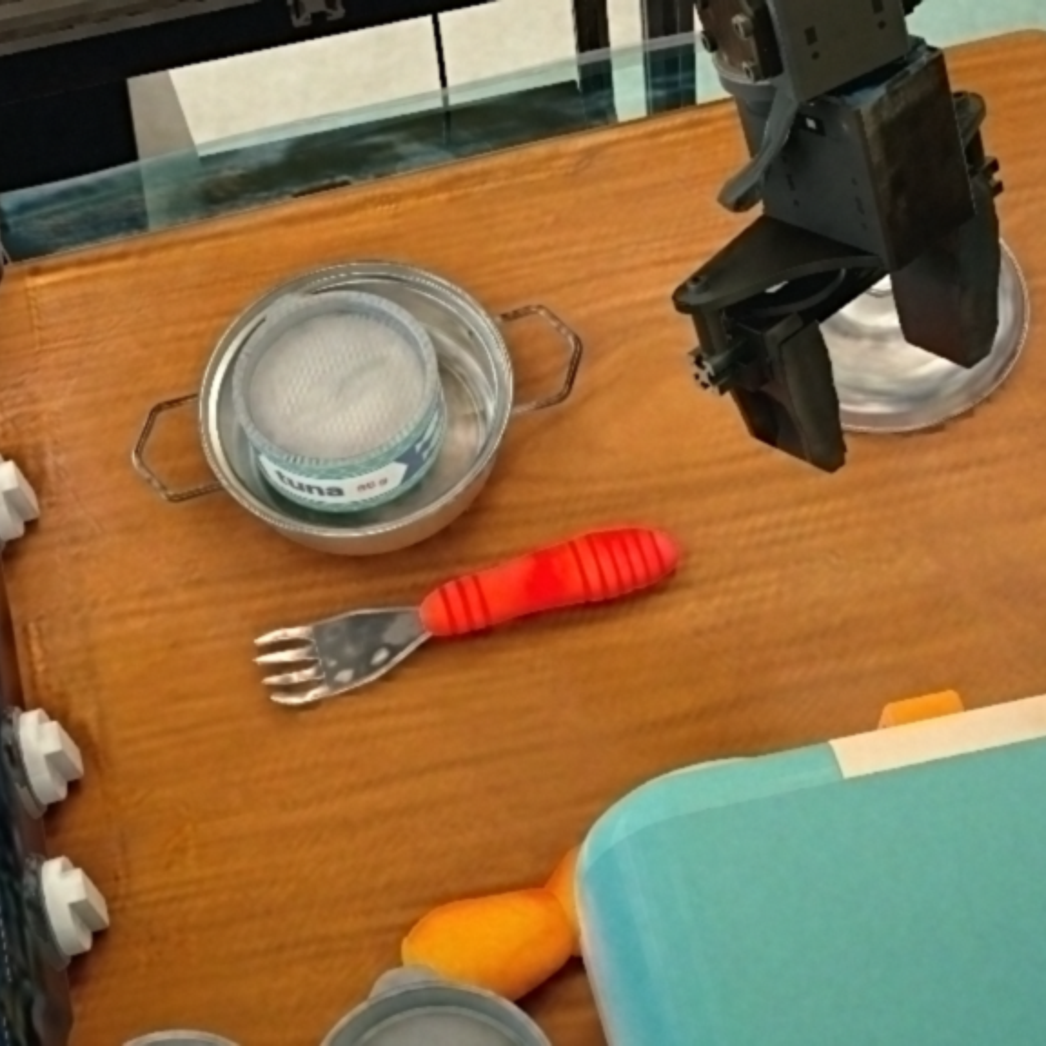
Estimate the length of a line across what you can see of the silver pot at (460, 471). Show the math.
Actual span ≈ 10.0 cm
Opposite edges: (250, 305), (467, 506)
Span in the image = √((467 − 250)² + (506 − 305)²) = 296 px
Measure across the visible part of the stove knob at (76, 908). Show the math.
Actual span ≈ 2.9 cm
Opposite edges: (60, 857), (90, 949)
Span in the image = √((90 − 60)² + (949 − 857)²) = 97 px
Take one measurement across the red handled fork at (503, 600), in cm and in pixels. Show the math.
Actual span ≈ 11.8 cm
Opposite edges: (314, 659), (678, 547)
Span in the image = √((678 − 314)² + (659 − 547)²) = 381 px
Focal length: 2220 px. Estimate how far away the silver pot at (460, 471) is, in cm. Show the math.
Distance = focal length × actual span / span in the image = 2220 × 10.0 / 296 = 75.0 cm
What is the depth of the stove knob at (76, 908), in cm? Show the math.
Distance = focal length × actual span / span in the image = 2220 × 2.9 / 97 = 66.4 cm
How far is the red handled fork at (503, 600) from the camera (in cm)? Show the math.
Distance = focal length × actual span / span in the image = 2220 × 11.8 / 381 = 68.8 cm
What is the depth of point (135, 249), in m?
0.779
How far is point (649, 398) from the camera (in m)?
0.719
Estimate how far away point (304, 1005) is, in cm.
64.4
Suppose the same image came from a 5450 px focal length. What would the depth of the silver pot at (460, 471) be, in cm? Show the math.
Distance = focal length × actual span / span in the image = 5450 × 10.0 / 296 = 184.1 cm
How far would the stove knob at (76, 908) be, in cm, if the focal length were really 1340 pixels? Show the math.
Distance = focal length × actual span / span in the image = 1340 × 2.9 / 97 = 40.1 cm
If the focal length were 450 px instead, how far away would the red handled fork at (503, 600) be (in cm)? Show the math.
Distance = focal length × actual span / span in the image = 450 × 11.8 / 381 = 13.9 cm
